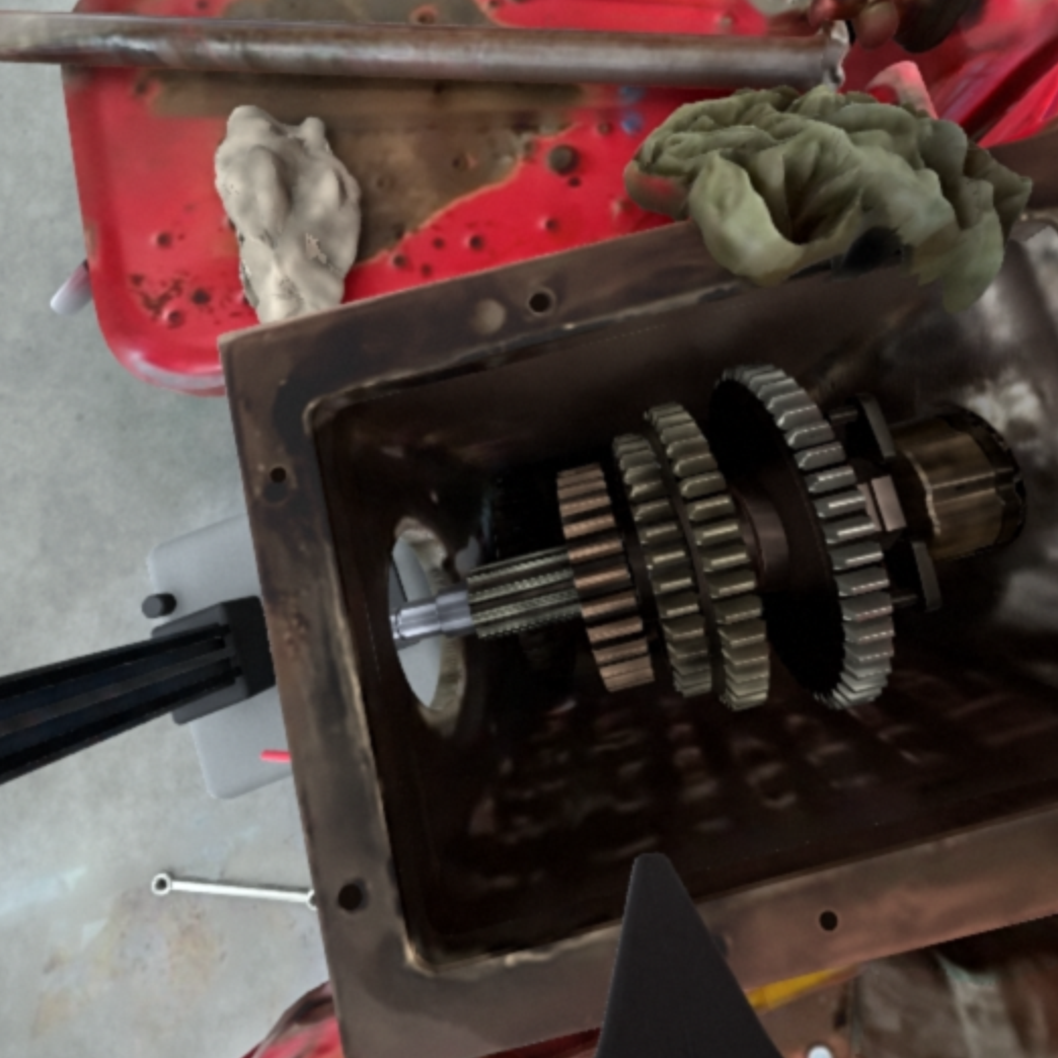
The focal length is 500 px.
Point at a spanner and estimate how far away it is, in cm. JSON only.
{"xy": [244, 888], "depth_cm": 99.5}
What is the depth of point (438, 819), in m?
0.246
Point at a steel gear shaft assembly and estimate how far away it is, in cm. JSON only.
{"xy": [696, 503], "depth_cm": 22.3}
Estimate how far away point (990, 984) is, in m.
0.196
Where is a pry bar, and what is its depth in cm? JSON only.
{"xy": [485, 61], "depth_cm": 25.9}
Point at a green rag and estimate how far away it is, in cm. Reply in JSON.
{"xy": [740, 148], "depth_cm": 19.0}
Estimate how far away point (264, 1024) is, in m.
0.976
